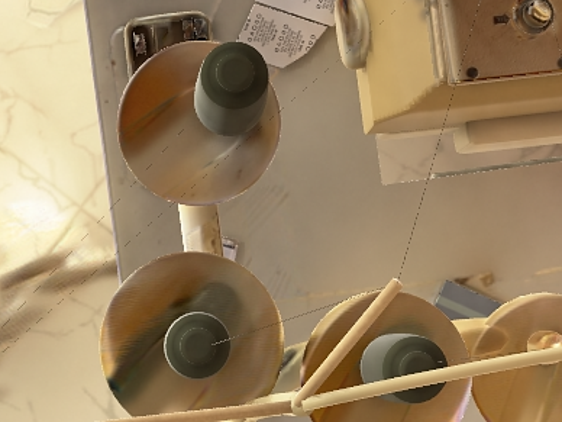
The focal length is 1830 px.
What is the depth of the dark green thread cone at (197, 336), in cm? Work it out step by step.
Real size ≈ 4.6 cm
Endpoints: (197, 311), (197, 379)
Size in the image = 379 - 311 = 68 px
Depth = focal length * real size / size in the image = 1830 * 4.6 / 68 = 123.8 cm
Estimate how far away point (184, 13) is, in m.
1.636
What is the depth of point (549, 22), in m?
1.455
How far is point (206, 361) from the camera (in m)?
1.237
